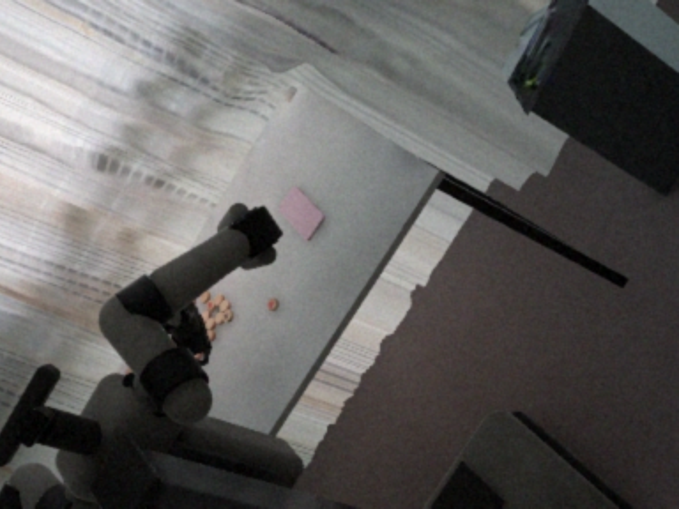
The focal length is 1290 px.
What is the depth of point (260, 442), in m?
2.210
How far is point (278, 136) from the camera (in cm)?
276.4
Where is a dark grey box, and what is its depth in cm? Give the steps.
Pixel: (577, 94)
Edge pixels: (581, 144), (641, 44)
Size in the image = √((641 - 581)² + (144 - 44)²) = 117 px
Physical size ≈ 23.5 cm
Depth = focal length × physical size / size in the image = 1290 × 23.5 / 117 = 259.1 cm
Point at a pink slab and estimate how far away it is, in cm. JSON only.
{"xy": [310, 220], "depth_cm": 259.0}
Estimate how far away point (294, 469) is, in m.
2.234
